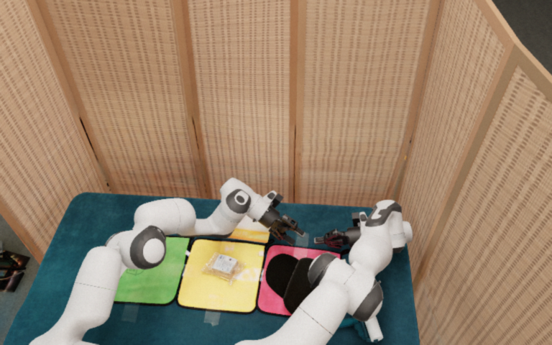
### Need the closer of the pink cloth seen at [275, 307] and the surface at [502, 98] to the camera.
The surface at [502, 98], I think.

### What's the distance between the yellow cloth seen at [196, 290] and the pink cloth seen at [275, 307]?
0.30 m or so.

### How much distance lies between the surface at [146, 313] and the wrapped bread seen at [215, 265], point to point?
It comes to 0.29 m.

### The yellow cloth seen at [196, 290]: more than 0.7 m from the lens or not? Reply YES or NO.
YES

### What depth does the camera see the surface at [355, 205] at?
About 2.21 m.

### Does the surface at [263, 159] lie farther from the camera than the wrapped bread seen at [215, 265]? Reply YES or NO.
YES

